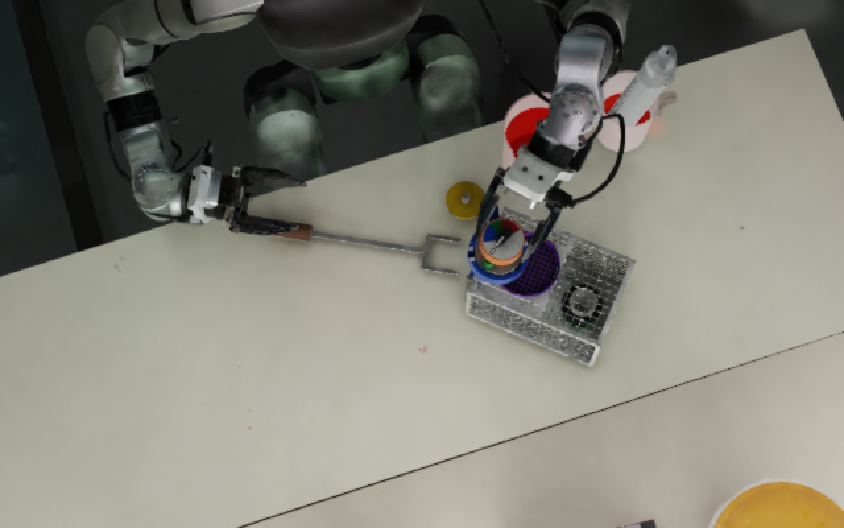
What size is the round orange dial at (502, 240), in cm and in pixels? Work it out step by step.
Actual span ≈ 5.3 cm
Opposite edges: (502, 218), (502, 265)
Span in pixels = 265 - 218 = 47 px
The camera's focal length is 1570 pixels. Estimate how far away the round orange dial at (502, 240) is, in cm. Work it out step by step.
Depth = focal length × actual span / span in pixels = 1570 × 5.3 / 47 = 177.0 cm
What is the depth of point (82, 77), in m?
2.907
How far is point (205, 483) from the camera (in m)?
1.892
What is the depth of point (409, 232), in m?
1.986
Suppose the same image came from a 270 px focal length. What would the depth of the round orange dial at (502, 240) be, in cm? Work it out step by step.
Depth = focal length × actual span / span in pixels = 270 × 5.3 / 47 = 30.4 cm
